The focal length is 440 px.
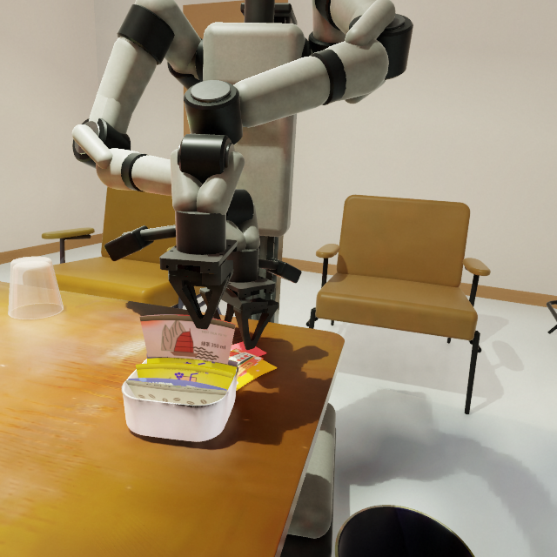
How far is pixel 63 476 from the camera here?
1.433ft

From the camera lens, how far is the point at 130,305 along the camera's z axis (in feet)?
3.018

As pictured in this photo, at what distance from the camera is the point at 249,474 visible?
1.486 feet

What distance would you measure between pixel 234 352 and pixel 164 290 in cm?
111.4

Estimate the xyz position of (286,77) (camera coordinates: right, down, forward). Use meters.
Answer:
(0.010, -0.241, 0.522)

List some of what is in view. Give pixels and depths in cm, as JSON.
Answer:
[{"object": "blue card", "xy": [160, 381], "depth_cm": 51.6}, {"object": "golden yellow card", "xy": [249, 377], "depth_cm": 64.2}, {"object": "clear cup", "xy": [32, 274], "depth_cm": 81.0}, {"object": "white dish", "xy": [171, 413], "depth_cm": 48.4}, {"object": "pale pink illustrated card", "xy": [185, 335], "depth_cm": 54.4}, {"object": "chair", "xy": [421, 279], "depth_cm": 207.6}]

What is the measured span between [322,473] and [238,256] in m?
0.674

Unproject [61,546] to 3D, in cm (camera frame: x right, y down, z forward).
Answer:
(-17.9, 22.2, 36.0)

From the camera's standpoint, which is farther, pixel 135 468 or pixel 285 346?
pixel 285 346

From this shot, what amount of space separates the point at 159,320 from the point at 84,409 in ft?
0.490

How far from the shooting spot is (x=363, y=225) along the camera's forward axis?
213.9 cm

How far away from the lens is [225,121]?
0.495 metres

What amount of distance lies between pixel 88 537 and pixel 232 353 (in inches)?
14.24

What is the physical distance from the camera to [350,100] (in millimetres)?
607

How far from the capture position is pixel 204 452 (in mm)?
483

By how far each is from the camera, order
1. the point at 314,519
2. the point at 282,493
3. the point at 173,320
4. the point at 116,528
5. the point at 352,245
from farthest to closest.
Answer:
the point at 352,245 → the point at 314,519 → the point at 173,320 → the point at 282,493 → the point at 116,528

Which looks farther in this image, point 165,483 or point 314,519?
point 314,519

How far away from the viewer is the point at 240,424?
0.537 metres
